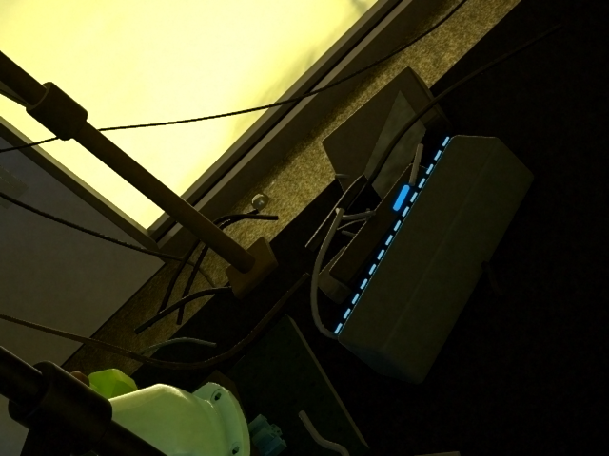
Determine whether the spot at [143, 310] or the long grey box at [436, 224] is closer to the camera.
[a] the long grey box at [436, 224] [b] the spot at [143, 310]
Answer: [a] the long grey box at [436, 224]
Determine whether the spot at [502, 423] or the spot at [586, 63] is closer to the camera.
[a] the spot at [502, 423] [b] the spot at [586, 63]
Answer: [a] the spot at [502, 423]
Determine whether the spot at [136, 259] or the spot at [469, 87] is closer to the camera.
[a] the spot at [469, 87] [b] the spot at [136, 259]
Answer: [a] the spot at [469, 87]
